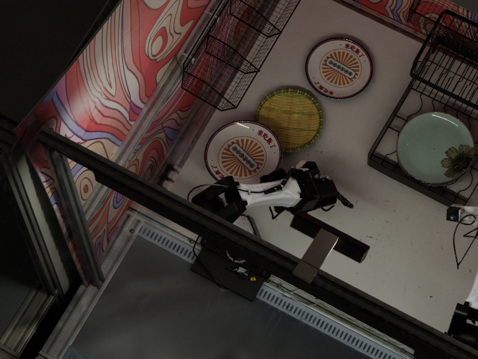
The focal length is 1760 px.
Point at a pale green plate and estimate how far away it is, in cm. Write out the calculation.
Pixel: (419, 141)
Opposite edges: (396, 147), (474, 147)
Size in pixels = 474 − 396 = 78 px
Actual size ≈ 20.0 cm
Distance from the camera = focal length × actual size / size in pixels = 1760 × 20.0 / 78 = 451.3 cm
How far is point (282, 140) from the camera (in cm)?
458.6
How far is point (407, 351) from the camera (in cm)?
439.7
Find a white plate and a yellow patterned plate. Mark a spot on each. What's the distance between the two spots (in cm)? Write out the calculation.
White plate: at (333, 62), depth ≈ 466.8 cm
Yellow patterned plate: at (287, 108), depth ≈ 462.1 cm
Gap across the image ≈ 17.7 cm
Depth gap = 466.8 − 462.1 = 4.7 cm
Straight-line distance = √(gap across the image² + depth gap²) = √(17.7² + 4.7²) = 18.3 cm
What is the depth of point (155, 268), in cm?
448.4
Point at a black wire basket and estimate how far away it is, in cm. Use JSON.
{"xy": [254, 28], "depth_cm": 442.0}
